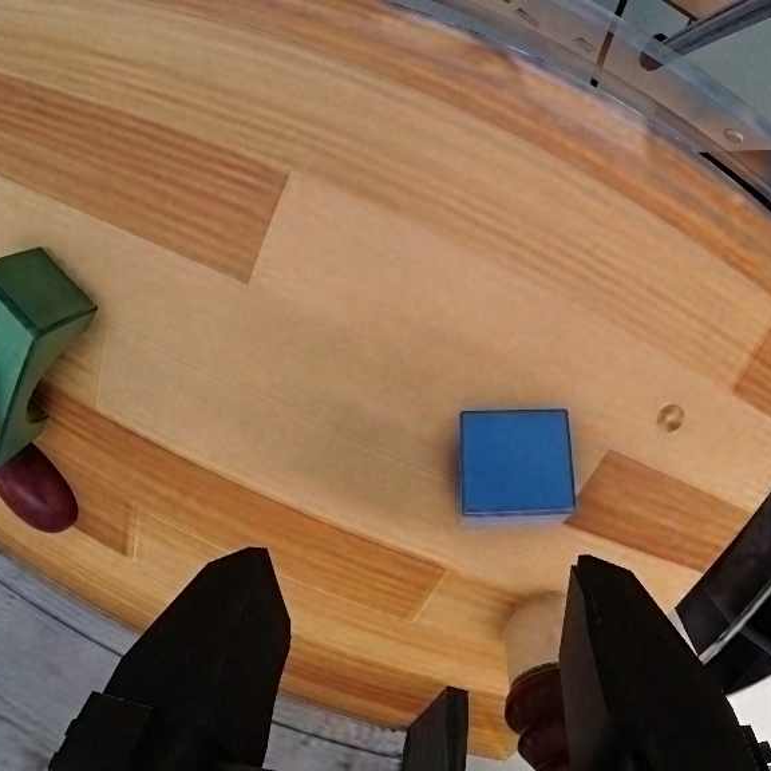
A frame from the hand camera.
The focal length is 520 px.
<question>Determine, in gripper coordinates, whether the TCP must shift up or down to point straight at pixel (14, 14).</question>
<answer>up</answer>
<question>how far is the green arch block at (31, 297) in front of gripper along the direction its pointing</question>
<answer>3.8 centimeters</answer>
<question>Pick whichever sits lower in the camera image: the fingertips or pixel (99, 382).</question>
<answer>the fingertips</answer>
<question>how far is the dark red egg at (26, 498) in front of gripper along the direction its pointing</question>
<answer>4.5 centimeters</answer>
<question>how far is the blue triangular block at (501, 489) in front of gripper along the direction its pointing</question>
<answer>4.2 centimeters</answer>
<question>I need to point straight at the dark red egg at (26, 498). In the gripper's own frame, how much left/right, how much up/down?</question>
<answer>left: 14.4 centimeters; down: 2.1 centimeters</answer>
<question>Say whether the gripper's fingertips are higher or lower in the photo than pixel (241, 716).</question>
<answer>higher</answer>
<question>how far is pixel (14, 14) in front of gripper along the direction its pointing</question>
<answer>5.8 centimeters</answer>
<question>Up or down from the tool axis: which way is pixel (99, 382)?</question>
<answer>up</answer>
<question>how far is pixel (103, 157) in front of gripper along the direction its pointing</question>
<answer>5.9 centimeters</answer>
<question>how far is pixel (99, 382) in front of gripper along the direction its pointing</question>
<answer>5.9 centimeters</answer>
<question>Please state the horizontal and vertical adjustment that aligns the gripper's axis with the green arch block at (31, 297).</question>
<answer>left: 10.4 centimeters; up: 5.0 centimeters</answer>
